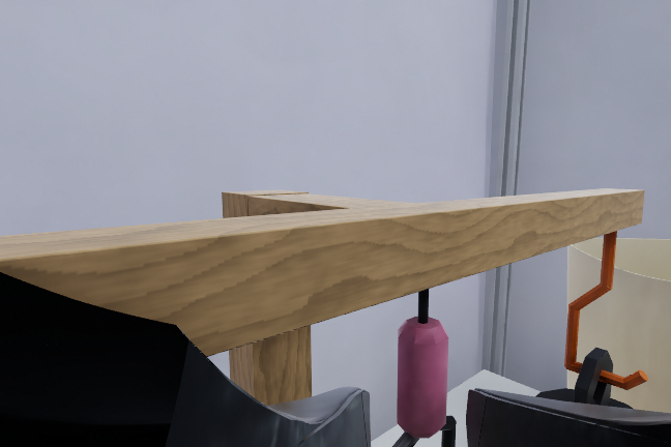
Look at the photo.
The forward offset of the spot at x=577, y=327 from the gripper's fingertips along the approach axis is 0.094 m.
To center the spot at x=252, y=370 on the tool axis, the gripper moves 0.054 m to the left and 0.033 m down.
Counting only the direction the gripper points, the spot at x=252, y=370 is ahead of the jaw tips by 0.036 m.
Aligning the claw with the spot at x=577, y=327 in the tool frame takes 0.088 m to the right and 0.060 m down.
